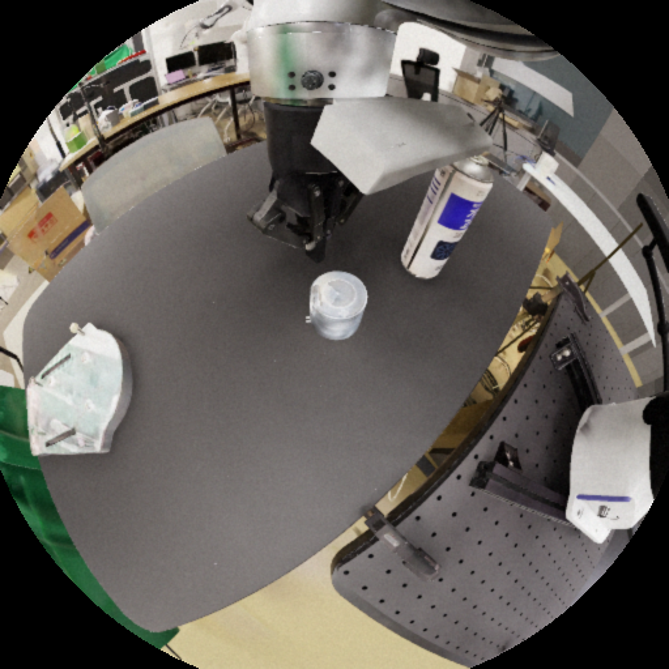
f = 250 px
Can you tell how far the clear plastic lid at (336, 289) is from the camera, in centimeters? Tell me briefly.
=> About 24.6 cm.
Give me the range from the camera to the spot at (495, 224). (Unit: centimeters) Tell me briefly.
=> Looks like 41.1 cm.
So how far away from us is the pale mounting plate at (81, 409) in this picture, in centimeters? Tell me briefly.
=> About 19.0 cm from the camera.
